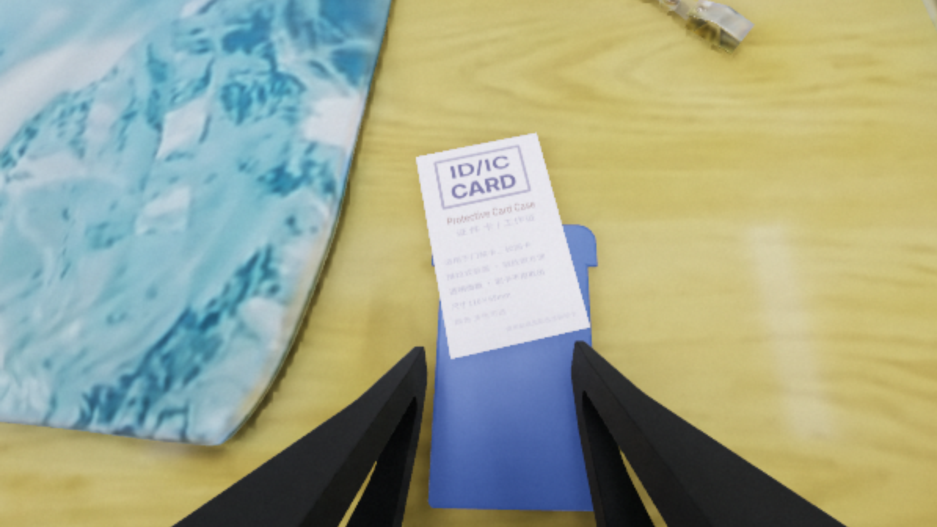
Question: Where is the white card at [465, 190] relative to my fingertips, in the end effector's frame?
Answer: 1.4 centimetres to the left, 3.9 centimetres up and 5.7 centimetres forward

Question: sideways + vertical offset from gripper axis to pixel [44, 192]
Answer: 18.9 centimetres to the left and 3.9 centimetres up

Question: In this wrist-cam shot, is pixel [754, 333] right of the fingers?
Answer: yes

